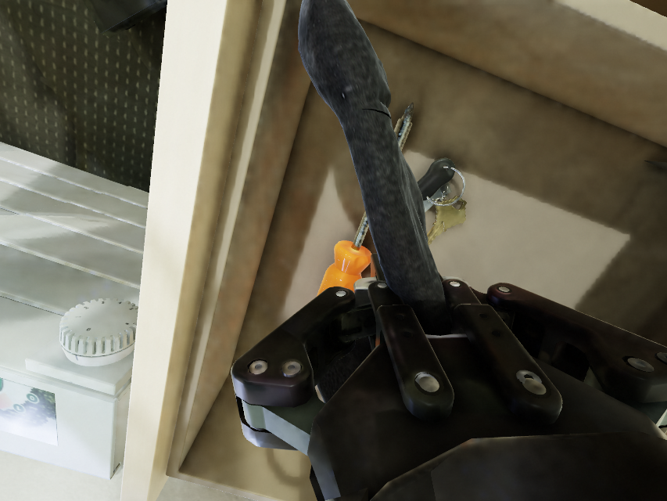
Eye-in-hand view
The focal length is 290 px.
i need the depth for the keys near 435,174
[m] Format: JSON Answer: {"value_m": 0.201}
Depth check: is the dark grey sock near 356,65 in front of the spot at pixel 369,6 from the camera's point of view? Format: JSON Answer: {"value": true}
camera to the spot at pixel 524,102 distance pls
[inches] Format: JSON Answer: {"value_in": 7.5}
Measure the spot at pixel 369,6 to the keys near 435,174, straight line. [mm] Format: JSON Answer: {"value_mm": 104}
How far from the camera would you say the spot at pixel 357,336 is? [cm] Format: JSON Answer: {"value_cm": 12.5}
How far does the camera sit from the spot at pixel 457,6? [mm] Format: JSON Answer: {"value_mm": 126}
